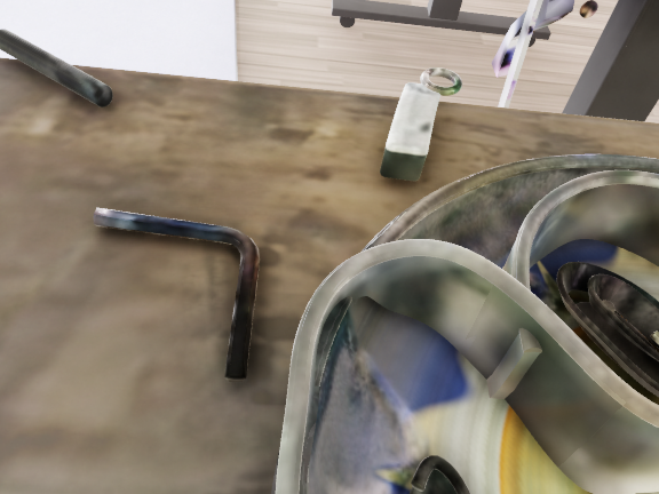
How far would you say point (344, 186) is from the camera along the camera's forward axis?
0.868ft

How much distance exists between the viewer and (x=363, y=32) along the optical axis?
5.782 feet

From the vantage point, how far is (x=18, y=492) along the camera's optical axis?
0.172 meters

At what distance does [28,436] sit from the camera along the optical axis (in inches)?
7.19

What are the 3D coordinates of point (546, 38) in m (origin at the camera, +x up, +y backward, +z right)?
(0.634, -1.756, 0.658)

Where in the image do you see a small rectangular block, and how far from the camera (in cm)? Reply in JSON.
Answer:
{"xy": [406, 132], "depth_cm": 26.2}

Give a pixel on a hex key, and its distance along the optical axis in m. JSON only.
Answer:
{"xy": [249, 286], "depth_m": 0.217}

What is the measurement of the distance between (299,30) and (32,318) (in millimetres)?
1661

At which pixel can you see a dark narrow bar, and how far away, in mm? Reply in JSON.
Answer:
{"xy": [71, 81], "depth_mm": 277}

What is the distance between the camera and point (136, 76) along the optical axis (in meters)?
0.299

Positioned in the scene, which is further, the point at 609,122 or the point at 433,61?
the point at 433,61

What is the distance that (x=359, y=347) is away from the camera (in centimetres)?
18.4

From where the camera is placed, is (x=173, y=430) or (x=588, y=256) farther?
(x=588, y=256)

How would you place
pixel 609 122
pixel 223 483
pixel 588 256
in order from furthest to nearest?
pixel 609 122
pixel 588 256
pixel 223 483

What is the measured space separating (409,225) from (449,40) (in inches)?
68.40

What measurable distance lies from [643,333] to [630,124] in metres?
0.158

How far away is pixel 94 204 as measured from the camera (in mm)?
243

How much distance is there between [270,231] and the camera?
0.799 feet

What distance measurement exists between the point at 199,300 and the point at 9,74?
163mm

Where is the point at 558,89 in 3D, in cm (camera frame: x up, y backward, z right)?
(45.8, -168.2, 66.8)
